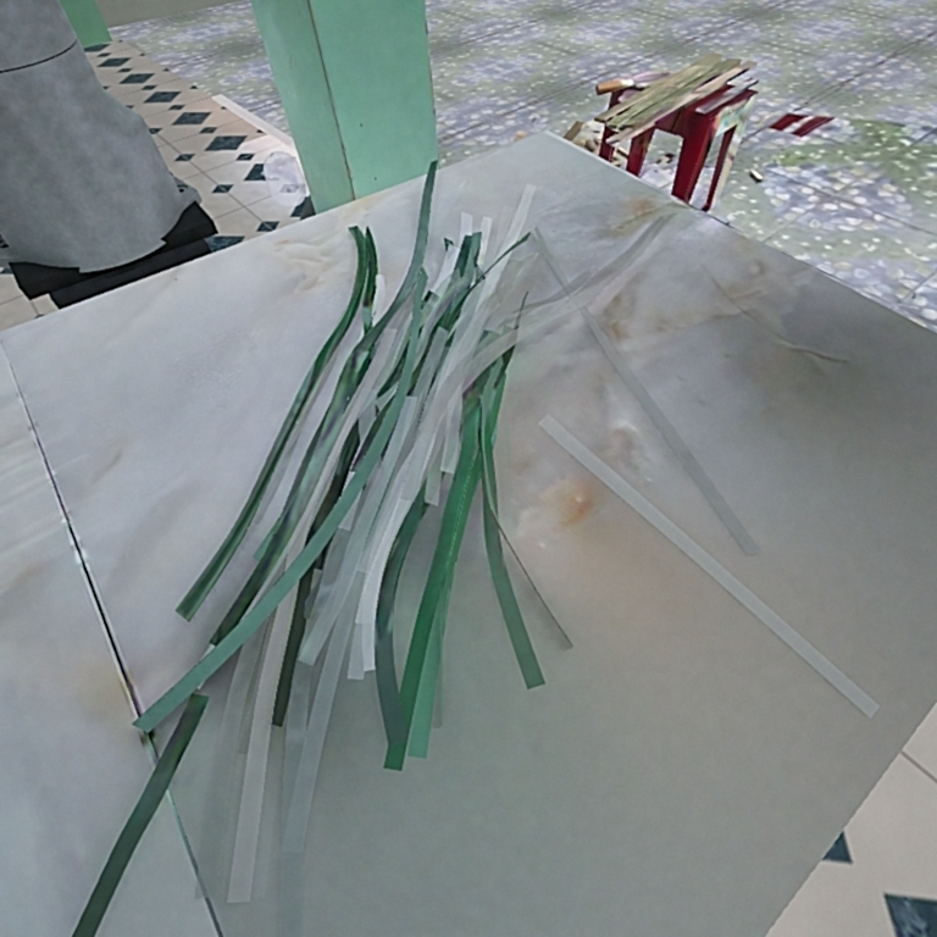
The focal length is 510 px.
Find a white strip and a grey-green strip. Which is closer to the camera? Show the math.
White strip: pixel (355, 547), depth ~ 29.9 cm
Grey-green strip: pixel (439, 311), depth ~ 40.4 cm
Depths: 29.9 < 40.4
Answer: white strip
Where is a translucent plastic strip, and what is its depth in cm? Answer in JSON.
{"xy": [240, 871], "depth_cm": 21.2}
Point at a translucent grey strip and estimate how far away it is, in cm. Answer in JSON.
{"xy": [289, 813], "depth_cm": 22.6}
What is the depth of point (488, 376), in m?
0.377
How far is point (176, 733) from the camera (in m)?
0.245
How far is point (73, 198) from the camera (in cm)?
41.9
